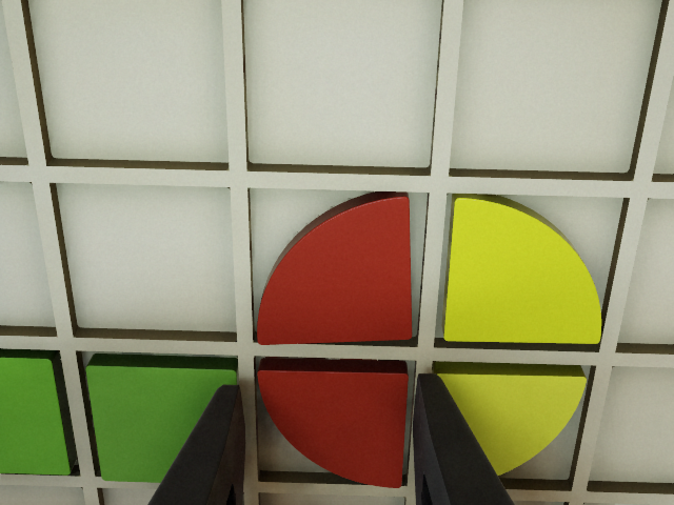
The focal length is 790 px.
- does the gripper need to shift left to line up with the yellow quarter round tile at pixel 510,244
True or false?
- false
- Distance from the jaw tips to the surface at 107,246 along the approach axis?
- Roughly 1.4 centimetres ahead of the tips.
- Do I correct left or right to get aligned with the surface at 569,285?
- Right!
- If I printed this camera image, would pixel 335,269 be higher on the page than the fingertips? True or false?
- True.
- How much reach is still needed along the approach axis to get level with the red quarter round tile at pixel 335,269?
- 0.9 centimetres from the fingertips.
